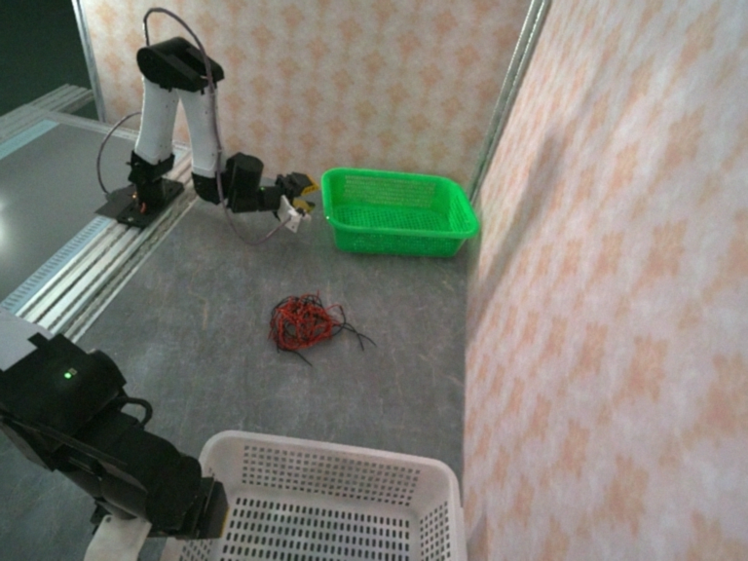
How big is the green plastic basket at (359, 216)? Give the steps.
Real span ≈ 37.9 cm
Edge pixels: (323, 208), (477, 216)
Span in pixels = √((477 - 323)² + (216 - 208)²) = 154 px
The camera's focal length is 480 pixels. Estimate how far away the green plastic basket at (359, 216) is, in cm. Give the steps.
Depth = focal length · real span / span in pixels = 480 · 37.9 / 154 = 118.1 cm
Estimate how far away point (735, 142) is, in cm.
32.7
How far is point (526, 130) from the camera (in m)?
0.957
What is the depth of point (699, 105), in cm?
38.1
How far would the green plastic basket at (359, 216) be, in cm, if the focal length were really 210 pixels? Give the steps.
Depth = focal length · real span / span in pixels = 210 · 37.9 / 154 = 51.7 cm
